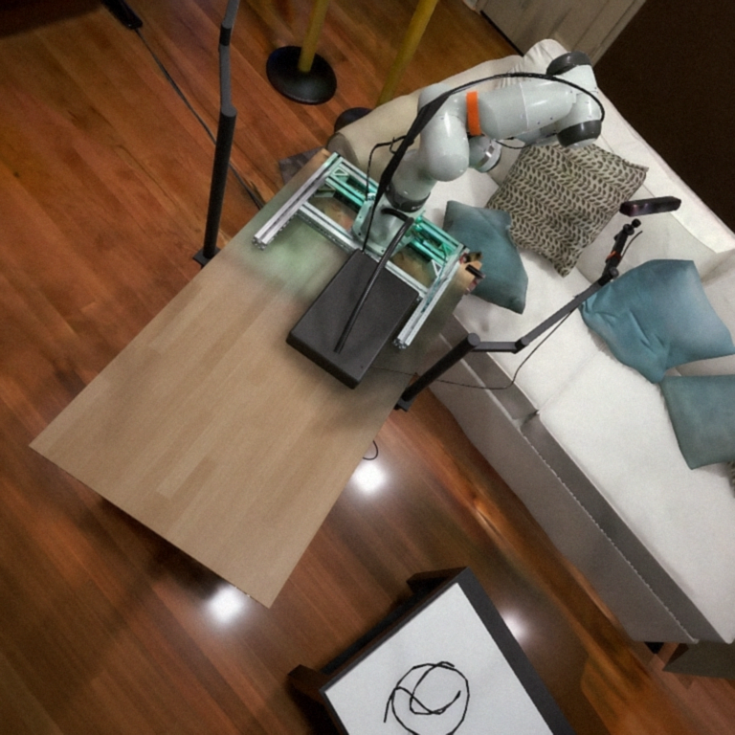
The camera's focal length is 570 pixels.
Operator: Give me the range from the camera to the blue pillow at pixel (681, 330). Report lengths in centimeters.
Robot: about 201 cm
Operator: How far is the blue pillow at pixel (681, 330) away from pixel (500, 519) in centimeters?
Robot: about 98 cm
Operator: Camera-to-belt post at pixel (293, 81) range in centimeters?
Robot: about 277 cm
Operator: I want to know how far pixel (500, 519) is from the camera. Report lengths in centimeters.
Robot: about 231 cm
